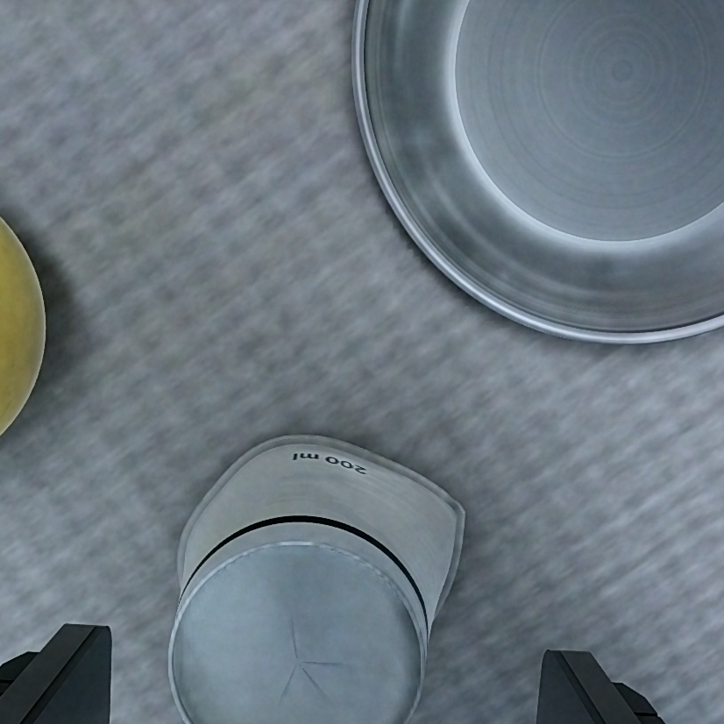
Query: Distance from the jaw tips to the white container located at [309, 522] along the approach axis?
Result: roughly 1.2 in
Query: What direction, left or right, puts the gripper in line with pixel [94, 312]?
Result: left
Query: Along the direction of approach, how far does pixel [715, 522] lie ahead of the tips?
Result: roughly 3.7 in
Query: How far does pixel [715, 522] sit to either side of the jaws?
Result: right 4.2 in
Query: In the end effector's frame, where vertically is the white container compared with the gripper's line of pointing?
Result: up 0.8 in
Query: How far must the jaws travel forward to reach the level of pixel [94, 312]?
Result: roughly 3.7 in
